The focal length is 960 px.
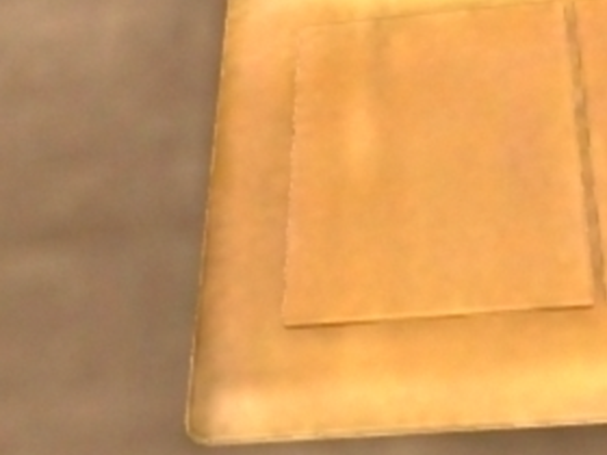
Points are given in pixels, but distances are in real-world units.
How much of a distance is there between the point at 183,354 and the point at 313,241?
0.035 metres

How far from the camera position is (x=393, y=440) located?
18.2cm

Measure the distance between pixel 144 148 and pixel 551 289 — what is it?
0.329 feet

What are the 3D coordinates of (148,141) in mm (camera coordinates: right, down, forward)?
(-35, -20, 229)

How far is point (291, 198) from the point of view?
207 millimetres

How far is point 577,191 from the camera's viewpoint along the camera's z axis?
190 mm

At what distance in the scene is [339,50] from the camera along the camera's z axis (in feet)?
0.727

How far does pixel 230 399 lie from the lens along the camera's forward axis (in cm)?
19.1

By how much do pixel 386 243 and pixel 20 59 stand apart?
0.111 m

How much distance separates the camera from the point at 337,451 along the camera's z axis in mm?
184

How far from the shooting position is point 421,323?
188 mm

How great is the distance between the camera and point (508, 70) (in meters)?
0.208

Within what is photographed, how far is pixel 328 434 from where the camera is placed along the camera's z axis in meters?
0.183

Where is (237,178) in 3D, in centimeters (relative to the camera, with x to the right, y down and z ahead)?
(-1.4, -1.1, 21.5)

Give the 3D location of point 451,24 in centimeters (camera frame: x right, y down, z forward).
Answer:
(3.4, -4.6, 21.7)

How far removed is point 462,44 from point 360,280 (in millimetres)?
61
